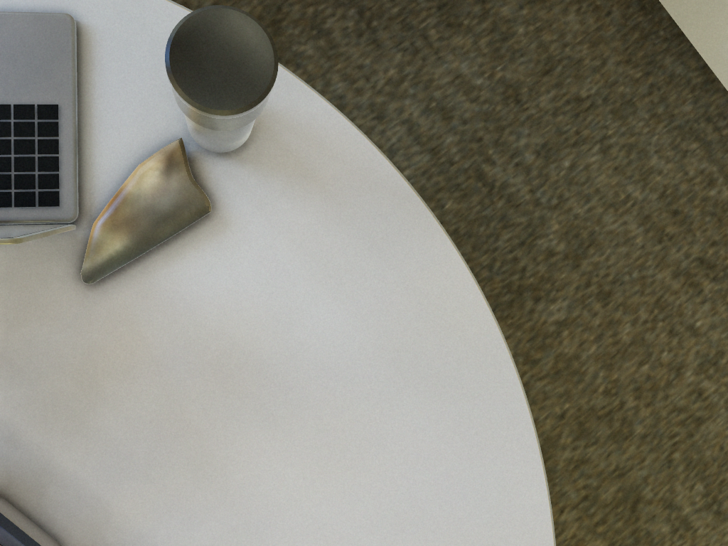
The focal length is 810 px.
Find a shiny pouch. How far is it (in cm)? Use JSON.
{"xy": [173, 190], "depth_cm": 81.1}
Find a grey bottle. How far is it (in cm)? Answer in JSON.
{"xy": [228, 99], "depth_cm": 63.5}
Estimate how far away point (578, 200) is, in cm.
168.9
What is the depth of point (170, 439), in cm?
82.3
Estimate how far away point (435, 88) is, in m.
1.64
